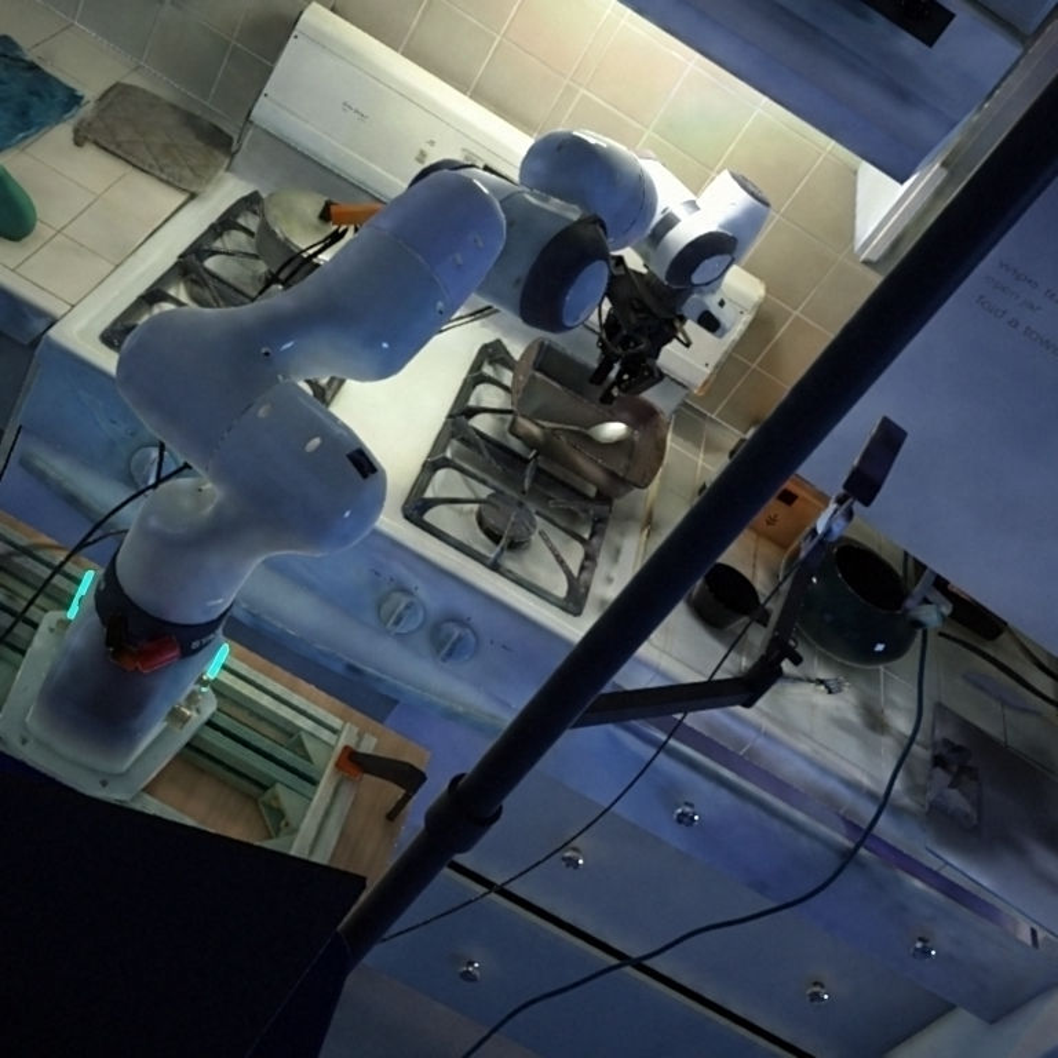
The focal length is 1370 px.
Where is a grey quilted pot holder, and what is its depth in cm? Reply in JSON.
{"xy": [135, 109], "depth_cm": 193.5}
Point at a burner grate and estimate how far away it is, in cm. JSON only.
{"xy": [579, 595], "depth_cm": 167.9}
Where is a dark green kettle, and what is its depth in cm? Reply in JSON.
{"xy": [845, 598], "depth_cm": 184.8}
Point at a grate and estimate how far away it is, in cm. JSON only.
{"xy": [506, 360], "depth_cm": 200.9}
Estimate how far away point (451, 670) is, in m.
1.681
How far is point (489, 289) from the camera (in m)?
1.274
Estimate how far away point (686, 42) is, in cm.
140.0
